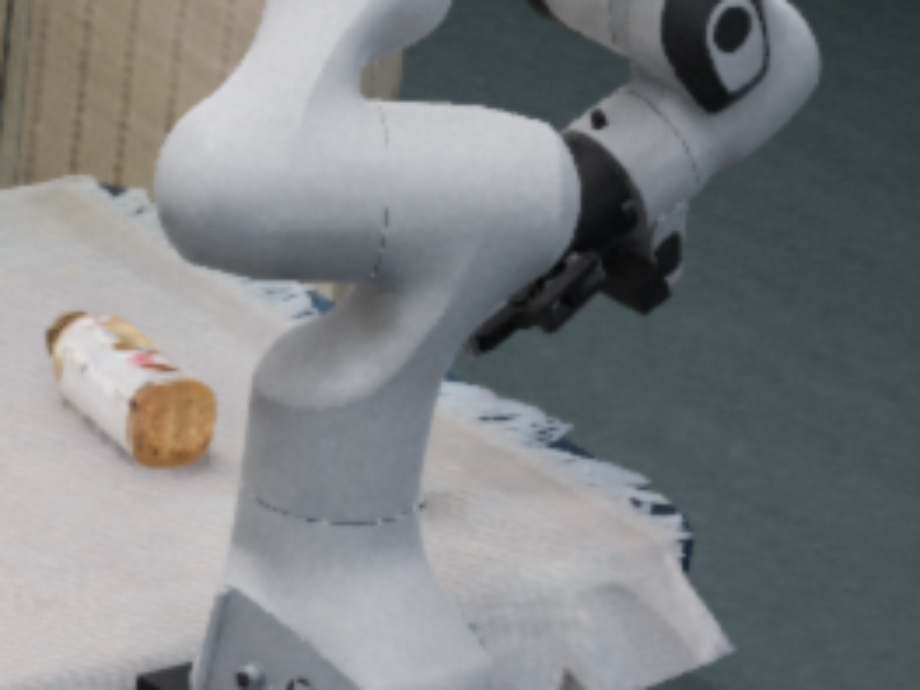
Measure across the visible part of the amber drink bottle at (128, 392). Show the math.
True span ≈ 6.6 cm
Edges: (101, 426), (163, 350)
Span in pixels = √((163 - 101)² + (426 - 350)²) = 98 px
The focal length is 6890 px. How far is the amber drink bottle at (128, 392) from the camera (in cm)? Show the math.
Depth = focal length · true span / span in pixels = 6890 · 6.6 / 98 = 464.0 cm
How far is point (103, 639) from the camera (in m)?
4.332
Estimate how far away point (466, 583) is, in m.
4.473
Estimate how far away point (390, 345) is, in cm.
412.1
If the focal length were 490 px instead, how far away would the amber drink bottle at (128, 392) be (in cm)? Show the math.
Depth = focal length · true span / span in pixels = 490 · 6.6 / 98 = 33.0 cm
